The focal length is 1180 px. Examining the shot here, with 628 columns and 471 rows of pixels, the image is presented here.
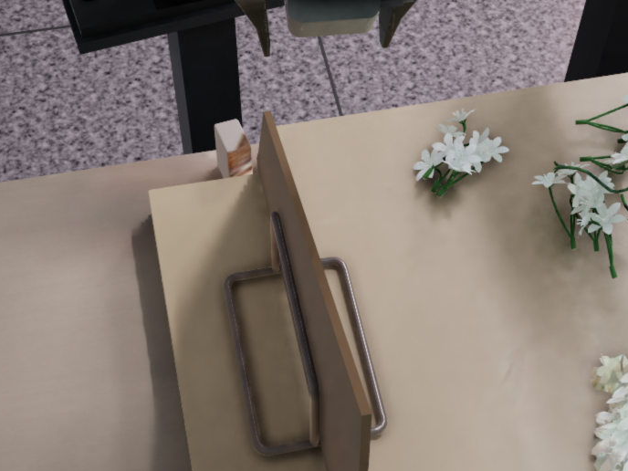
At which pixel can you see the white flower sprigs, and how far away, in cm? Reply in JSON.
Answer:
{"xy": [461, 158], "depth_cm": 89.8}

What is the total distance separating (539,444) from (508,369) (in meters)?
0.06

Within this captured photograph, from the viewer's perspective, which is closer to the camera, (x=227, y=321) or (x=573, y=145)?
(x=227, y=321)

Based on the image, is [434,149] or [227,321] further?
[434,149]

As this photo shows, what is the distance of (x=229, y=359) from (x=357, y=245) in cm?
13.2

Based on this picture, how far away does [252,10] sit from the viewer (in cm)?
64.0

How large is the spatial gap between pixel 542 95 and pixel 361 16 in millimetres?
463

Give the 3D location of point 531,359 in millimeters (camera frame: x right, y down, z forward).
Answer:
(153, 87, 828)

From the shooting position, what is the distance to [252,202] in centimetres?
90.4

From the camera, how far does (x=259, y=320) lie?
2.771ft

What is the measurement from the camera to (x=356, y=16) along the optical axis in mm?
536

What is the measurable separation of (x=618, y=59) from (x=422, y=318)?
57.5 cm

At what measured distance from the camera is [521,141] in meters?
0.94

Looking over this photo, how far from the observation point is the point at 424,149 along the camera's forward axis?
935 mm

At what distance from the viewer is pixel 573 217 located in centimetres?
87.8

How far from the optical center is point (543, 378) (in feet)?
2.69

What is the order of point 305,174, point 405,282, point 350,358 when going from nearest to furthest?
point 350,358 < point 405,282 < point 305,174

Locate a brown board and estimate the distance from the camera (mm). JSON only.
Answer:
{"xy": [348, 439], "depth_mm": 631}

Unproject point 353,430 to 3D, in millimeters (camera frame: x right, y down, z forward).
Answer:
(20, 99, 602)
